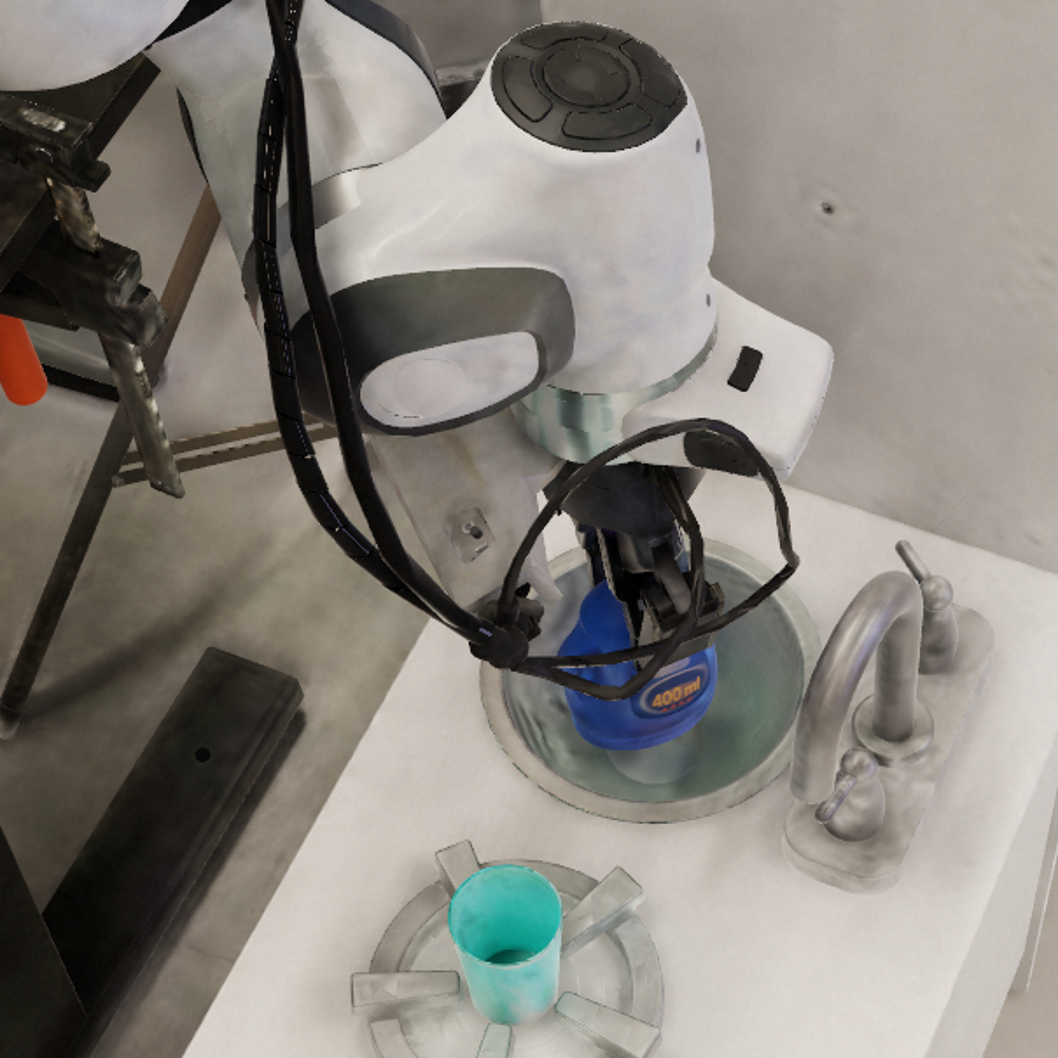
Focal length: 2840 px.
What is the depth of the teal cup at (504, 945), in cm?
119.4
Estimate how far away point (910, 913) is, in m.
1.286
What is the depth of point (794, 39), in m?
1.159
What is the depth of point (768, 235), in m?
1.266
